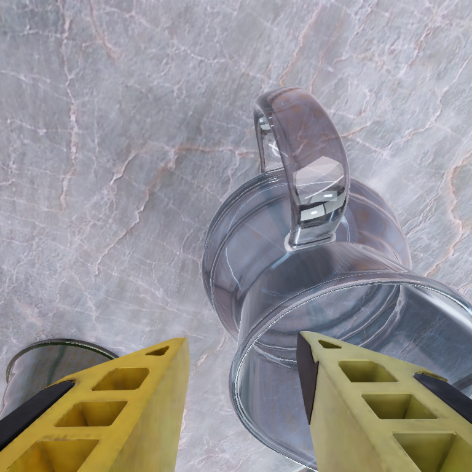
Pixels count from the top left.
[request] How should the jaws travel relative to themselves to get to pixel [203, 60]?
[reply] left by 19 mm, up by 104 mm and forward by 77 mm
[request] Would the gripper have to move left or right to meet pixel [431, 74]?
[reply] right
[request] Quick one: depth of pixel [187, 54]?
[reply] 121 mm
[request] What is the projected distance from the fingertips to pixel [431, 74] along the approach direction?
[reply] 79 mm
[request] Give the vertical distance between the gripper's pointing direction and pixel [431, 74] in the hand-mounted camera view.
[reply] up by 99 mm
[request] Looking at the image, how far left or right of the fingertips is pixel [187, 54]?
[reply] left by 26 mm
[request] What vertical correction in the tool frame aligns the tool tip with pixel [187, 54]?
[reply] up by 107 mm
